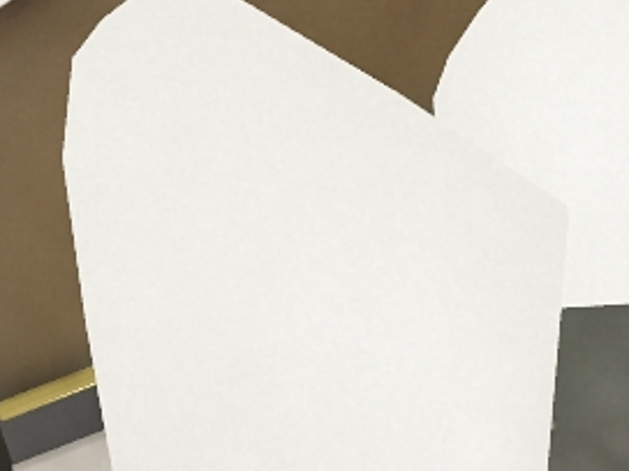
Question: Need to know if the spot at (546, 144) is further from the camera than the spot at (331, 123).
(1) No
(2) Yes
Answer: (2) Yes

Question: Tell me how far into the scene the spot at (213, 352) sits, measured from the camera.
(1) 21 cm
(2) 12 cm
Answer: (2) 12 cm

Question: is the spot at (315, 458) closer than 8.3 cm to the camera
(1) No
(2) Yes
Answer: (1) No

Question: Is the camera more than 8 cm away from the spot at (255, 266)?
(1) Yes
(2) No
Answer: (1) Yes

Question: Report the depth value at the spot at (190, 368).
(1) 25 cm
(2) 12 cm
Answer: (2) 12 cm

